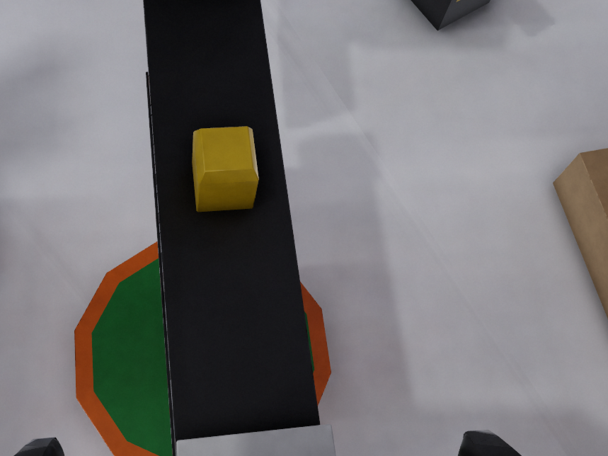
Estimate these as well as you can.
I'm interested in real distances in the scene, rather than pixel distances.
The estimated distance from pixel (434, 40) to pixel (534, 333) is 15.6 centimetres.
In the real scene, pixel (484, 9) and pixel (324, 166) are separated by 13.0 centimetres, point to point.
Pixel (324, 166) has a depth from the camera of 39.2 centimetres.
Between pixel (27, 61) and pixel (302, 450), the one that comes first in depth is pixel (302, 450).
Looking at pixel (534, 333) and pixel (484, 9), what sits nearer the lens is pixel (534, 333).
